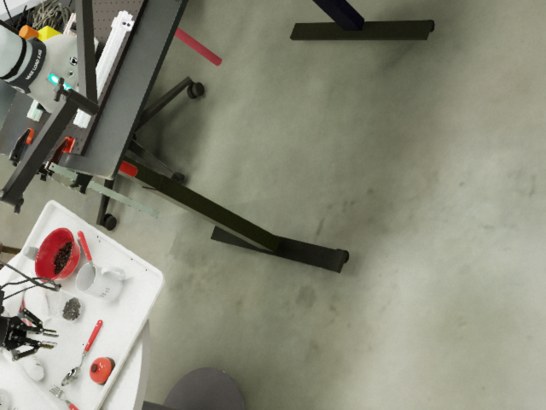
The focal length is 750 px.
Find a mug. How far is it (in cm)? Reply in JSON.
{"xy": [106, 281], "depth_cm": 192.6}
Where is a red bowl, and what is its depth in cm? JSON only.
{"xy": [43, 260], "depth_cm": 217.4}
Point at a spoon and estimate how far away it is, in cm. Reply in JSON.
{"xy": [66, 380], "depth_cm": 194.7}
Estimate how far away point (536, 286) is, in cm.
205.6
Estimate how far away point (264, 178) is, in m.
2.850
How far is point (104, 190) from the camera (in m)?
1.968
